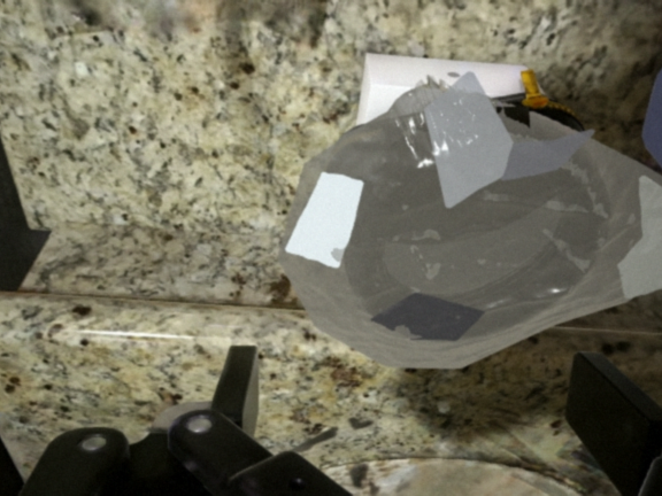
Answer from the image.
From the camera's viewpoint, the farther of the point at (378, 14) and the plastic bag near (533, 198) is the point at (378, 14).
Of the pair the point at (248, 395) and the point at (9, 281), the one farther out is the point at (9, 281).
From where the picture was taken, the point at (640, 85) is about 36 centimetres away.
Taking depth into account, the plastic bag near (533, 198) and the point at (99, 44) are 26 centimetres apart.
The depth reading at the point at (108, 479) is 9 centimetres.
